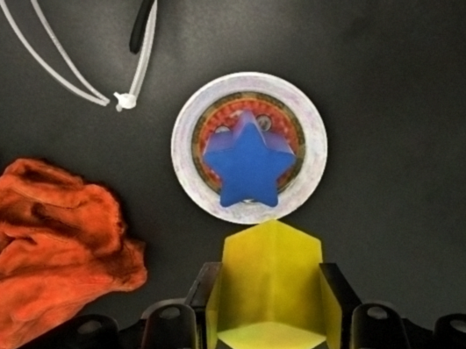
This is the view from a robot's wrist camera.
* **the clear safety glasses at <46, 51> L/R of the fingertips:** left
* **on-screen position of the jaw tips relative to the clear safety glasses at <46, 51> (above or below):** below
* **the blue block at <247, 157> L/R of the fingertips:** left
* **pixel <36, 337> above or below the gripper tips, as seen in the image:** below
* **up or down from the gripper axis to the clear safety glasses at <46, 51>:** up
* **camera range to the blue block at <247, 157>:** 15 cm
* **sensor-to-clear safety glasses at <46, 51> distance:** 15 cm
